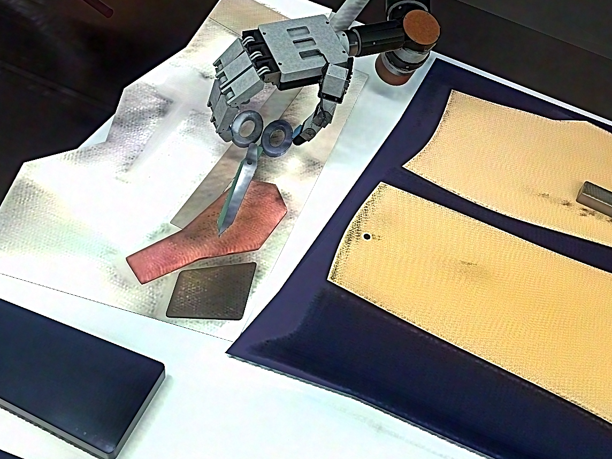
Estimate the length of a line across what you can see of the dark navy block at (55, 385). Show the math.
Actual span ≈ 13.5 cm
Opposite edges: (40, 425), (78, 329)
Span in the image = √((78 − 40)² + (425 − 329)²) = 103 px
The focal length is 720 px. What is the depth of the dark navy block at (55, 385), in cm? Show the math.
Depth = focal length × actual span / span in the image = 720 × 13.5 / 103 = 94.4 cm
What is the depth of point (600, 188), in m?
1.284
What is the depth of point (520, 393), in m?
1.080
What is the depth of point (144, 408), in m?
0.972
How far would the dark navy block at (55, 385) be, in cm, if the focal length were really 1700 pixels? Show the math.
Depth = focal length × actual span / span in the image = 1700 × 13.5 / 103 = 222.8 cm
